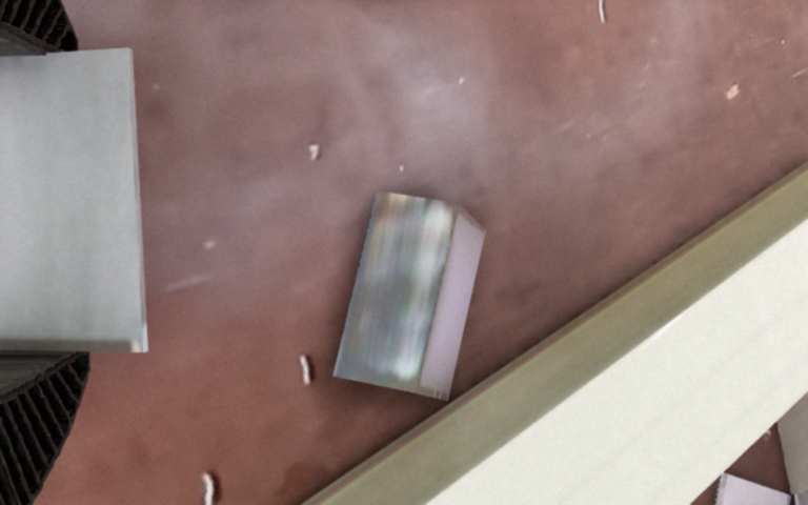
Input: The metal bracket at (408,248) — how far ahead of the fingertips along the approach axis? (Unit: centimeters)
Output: About 7.3 cm.
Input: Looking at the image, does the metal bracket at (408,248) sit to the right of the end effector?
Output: Yep.
